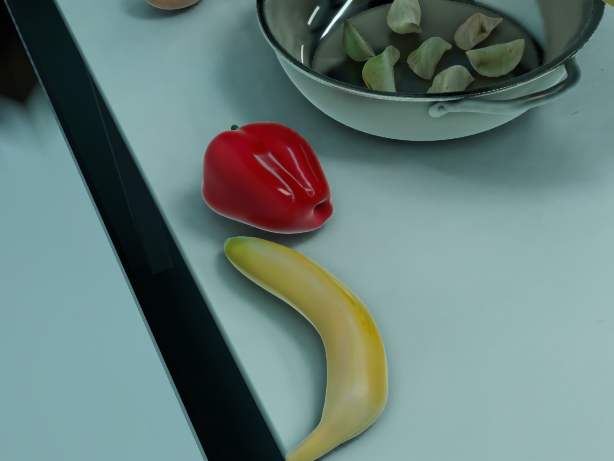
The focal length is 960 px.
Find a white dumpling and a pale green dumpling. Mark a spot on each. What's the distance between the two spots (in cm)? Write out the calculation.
White dumpling: at (409, 14), depth ≈ 84.0 cm
Pale green dumpling: at (505, 53), depth ≈ 79.6 cm
Offset across the image ≈ 8.6 cm
Depth offset = 84.0 − 79.6 = 4.4 cm
Total distance = √(offset across the image² + depth offset²) = √(8.6² + 4.4²) = 9.7 cm
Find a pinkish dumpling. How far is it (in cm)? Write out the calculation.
Position in the image: (478, 26)
Opposite edges: (468, 19), (485, 38)
Span in the image = √((485 − 468)² + (38 − 19)²) = 25 px
Physical span ≈ 2.3 cm
Depth = focal length × physical span / span in the image = 960 × 2.3 / 25 = 88.3 cm
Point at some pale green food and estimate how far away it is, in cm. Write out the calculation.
Position in the image: (378, 79)
Opposite edges: (364, 66), (393, 68)
Span in the image = √((393 − 364)² + (68 − 66)²) = 29 px
Physical span ≈ 2.5 cm
Depth = focal length × physical span / span in the image = 960 × 2.5 / 29 = 82.8 cm
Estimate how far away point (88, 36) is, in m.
0.897
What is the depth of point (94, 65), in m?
0.865
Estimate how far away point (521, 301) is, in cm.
64.0
